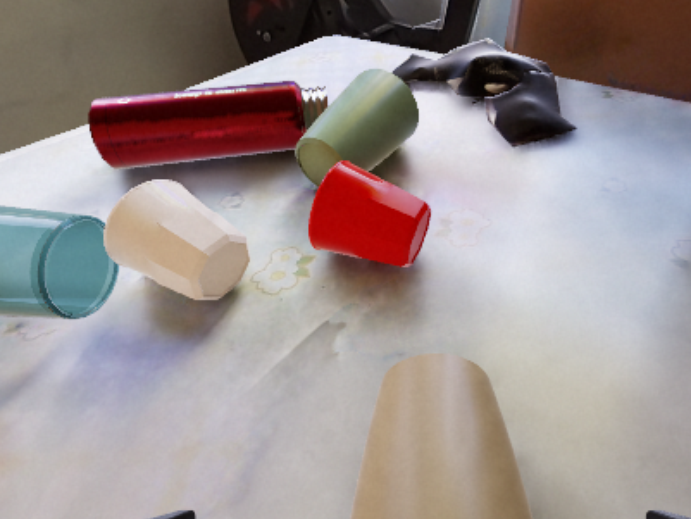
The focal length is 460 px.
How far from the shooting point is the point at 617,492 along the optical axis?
0.194 m

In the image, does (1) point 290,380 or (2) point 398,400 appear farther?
(1) point 290,380

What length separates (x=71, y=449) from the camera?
0.247m

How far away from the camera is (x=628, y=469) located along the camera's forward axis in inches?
7.86

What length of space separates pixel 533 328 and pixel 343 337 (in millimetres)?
114

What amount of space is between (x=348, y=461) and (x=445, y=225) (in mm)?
189

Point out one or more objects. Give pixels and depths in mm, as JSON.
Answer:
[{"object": "small white cup", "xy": [149, 212], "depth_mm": 292}, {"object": "red thermos bottle", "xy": [111, 125], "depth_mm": 408}, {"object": "red cup", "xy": [366, 199], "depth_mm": 287}, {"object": "green cup", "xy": [373, 135], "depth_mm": 370}]

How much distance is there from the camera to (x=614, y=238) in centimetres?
31.3

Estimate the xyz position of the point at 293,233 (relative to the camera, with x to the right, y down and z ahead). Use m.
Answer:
(-0.037, -0.020, 0.356)

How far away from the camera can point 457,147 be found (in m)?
0.430

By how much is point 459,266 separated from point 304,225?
126 mm

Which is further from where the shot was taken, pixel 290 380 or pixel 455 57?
pixel 455 57

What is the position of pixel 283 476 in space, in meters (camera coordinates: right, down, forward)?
(-0.027, 0.101, 0.221)

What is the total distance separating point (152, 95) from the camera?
419 mm

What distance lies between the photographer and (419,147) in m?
0.436

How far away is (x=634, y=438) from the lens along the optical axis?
209 millimetres

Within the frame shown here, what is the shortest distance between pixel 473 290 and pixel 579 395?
90 mm

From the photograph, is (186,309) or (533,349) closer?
(533,349)
